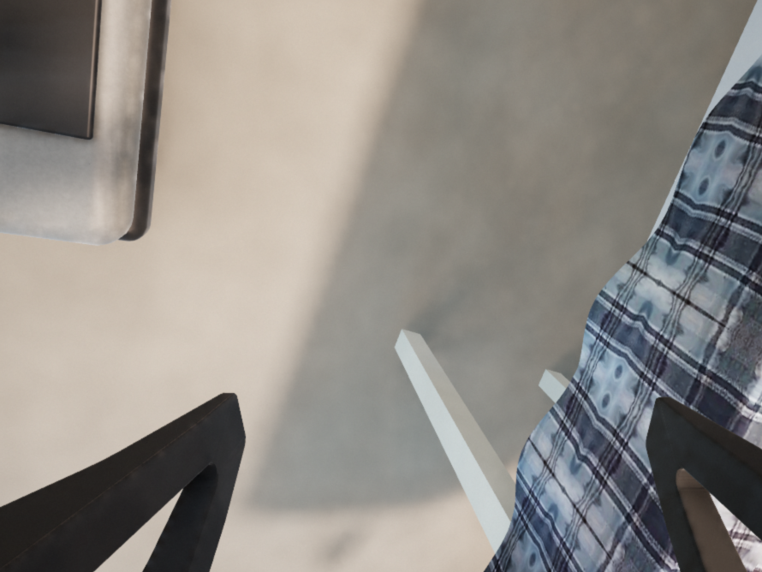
Input: Please estimate how far the point at (736, 138) lies ahead of the gripper tips along its pointing axis. I need it in meters. Reply in plain English.
Output: The point at (736, 138) is 0.254m ahead.
Input: To center the point at (536, 515) on the gripper's axis, what sideways and vertical motion is required? I need it in meters. Reply in plain English.
Output: Shift it 0.074m to the right and 0.282m down.
Input: Tell me the along-axis distance from the gripper's tips to the point at (536, 515). I need it in meters. Reply in plain English.
Output: The point at (536, 515) is 0.199m ahead.
Input: How big is the sideways gap from the hand to the point at (736, 138), and which way? I need it in meters. Reply in plain English.
Output: Just about 0.187m to the right.
Input: Where is the point at (537, 436) left-right relative to the gripper fingers, and how far? I need it in meters. Reply in plain English.
Output: 0.078m to the right, approximately.
Input: Up or down in the image to point at the point at (537, 436)? Reply in plain English.
Output: Down from the camera's view.
Input: What is the depth gap between the gripper fingertips and the point at (537, 436), along the approach direction only? I need it in meters. Reply in plain English.
Output: 0.240m from the fingertips.
